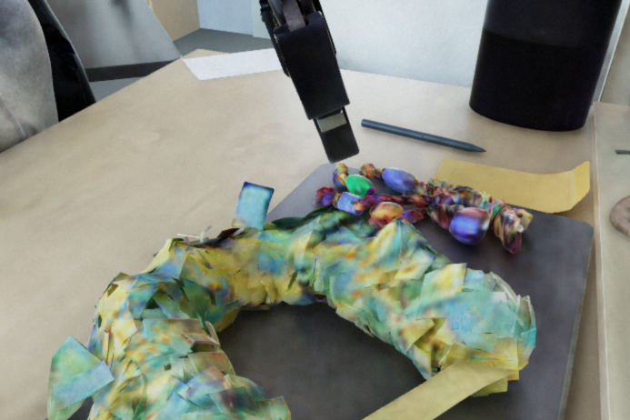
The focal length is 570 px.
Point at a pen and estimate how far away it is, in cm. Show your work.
Position in the image: (378, 127)
Endpoints: (360, 121), (486, 151)
Span in pixels = √((486 − 360)² + (151 − 121)²) = 130 px
True span ≈ 14.4 cm
Distance = focal length × true span ÷ span in pixels = 570 × 14.4 ÷ 130 = 63.1 cm
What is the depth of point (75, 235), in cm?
46.2
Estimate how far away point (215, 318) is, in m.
0.334
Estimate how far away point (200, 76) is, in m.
0.763
